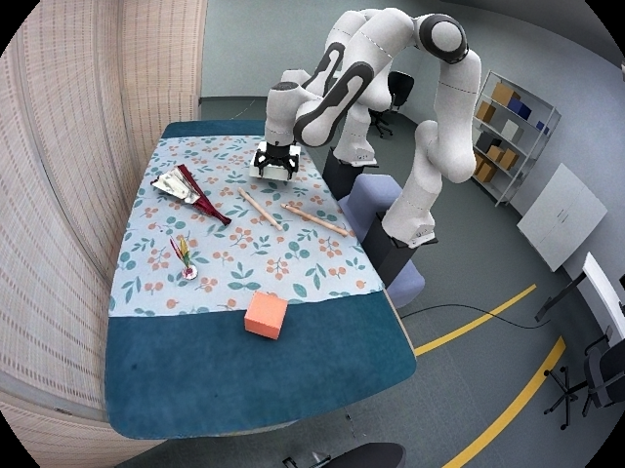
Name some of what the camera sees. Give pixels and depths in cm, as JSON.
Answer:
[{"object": "orange cube", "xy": [266, 319], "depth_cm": 46.2}, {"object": "feather-like ornament", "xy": [188, 272], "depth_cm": 54.7}, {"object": "wooden stick", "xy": [311, 217], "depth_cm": 77.6}]

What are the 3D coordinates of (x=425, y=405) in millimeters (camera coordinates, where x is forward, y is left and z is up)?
(1053, -632, -960)

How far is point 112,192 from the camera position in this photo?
0.806m

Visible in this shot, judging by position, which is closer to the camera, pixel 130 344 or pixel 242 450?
pixel 130 344

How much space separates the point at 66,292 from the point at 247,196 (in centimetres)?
61.3

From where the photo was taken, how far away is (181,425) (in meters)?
0.321

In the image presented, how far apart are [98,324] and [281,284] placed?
0.552 meters

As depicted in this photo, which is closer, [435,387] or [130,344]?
[130,344]

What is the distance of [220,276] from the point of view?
1.899 ft

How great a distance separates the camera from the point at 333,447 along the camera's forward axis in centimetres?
85.7

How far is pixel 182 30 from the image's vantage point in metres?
0.812

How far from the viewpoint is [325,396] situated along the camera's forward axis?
16.95 inches

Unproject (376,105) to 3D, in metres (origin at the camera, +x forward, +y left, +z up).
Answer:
(0.871, -0.254, 0.511)

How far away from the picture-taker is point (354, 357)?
1.654 feet

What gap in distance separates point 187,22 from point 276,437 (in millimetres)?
2026

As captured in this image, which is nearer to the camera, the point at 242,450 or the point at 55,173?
the point at 55,173

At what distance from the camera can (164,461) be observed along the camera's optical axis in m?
0.622

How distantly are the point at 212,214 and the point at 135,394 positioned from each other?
0.535 meters
